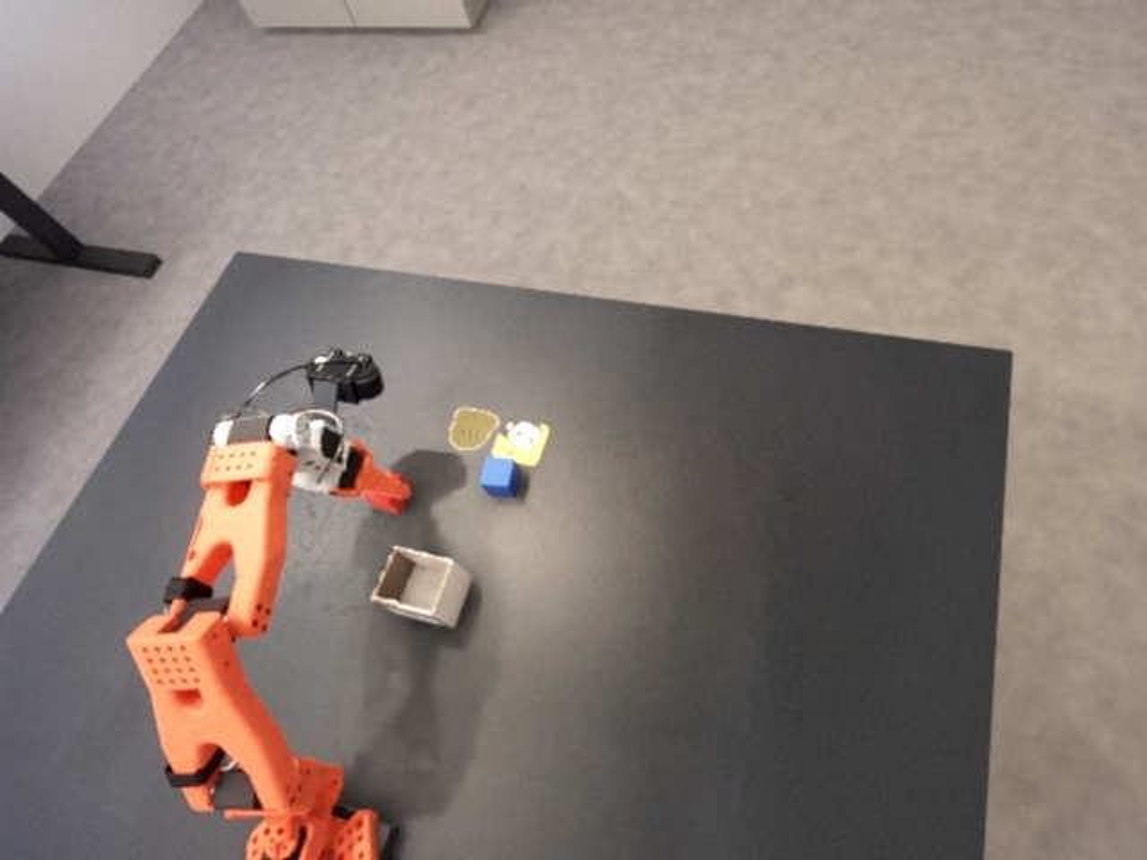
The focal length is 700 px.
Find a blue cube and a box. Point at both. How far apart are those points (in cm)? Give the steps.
Blue cube: at (493, 472), depth: about 65.2 cm
Box: at (427, 590), depth: about 63.9 cm
Gap across the image: about 12.3 cm
Depth gap = 65.2 - 63.9 = 1.3 cm
Straight-line distance = sqrt(gap across the image^2 + depth gap^2) = sqrt(12.3^2 + 1.3^2) = 12.4 cm
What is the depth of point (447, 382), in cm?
74.9
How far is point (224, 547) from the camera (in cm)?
46.6
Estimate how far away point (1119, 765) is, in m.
1.07
